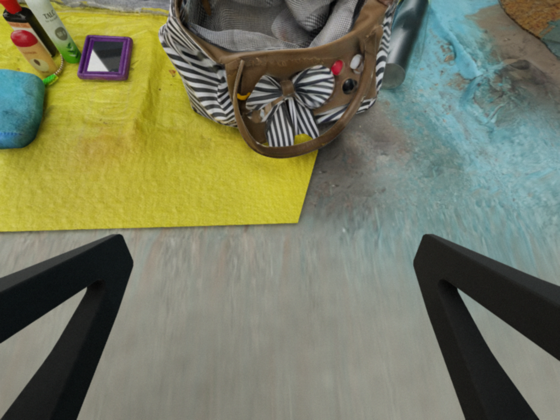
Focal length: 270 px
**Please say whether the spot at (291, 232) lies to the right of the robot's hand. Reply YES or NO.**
YES

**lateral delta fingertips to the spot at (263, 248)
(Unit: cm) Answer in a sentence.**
The side offset from the fingertips to the spot at (263, 248) works out to 2.5 cm to the left.

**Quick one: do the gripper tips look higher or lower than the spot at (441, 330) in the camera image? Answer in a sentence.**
The gripper tips are higher in the camera image.

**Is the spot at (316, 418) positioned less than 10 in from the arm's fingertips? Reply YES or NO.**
NO

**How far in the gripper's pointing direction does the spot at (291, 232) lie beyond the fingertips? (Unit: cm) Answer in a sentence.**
In the pointing direction, the distance still to close between the jaws and the spot at (291, 232) is 30.5 cm.

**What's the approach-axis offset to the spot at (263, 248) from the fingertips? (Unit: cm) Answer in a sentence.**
To be level with the spot at (263, 248), the gripper must still advance 27.6 cm.

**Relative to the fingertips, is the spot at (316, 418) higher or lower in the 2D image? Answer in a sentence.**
In the 2D image, the spot at (316, 418) appears lower than the fingertips.

